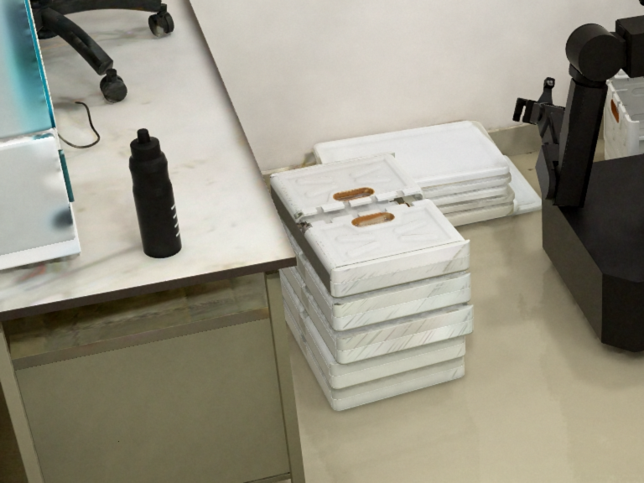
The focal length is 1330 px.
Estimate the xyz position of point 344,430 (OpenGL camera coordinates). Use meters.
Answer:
(0.054, -0.456, -3.210)

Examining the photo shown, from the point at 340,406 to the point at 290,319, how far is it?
14.66 inches

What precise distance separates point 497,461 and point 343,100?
4.747ft

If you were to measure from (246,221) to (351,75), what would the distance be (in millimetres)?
1542

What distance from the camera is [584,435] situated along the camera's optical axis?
10.205 ft

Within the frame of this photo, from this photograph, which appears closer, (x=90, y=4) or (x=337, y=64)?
(x=90, y=4)

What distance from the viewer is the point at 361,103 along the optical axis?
412.5 cm

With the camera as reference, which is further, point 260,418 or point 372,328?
point 372,328

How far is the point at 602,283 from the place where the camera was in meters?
3.240

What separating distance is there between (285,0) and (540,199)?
970 millimetres

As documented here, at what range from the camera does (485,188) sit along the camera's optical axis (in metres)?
3.911

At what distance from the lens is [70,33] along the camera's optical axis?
3.126m

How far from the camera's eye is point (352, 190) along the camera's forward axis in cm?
337.7

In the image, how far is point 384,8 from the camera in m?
3.984

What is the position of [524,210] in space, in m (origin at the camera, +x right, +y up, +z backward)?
(0.608, 0.094, -3.993)

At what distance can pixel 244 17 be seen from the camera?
3.909m

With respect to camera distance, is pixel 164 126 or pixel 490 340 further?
pixel 490 340
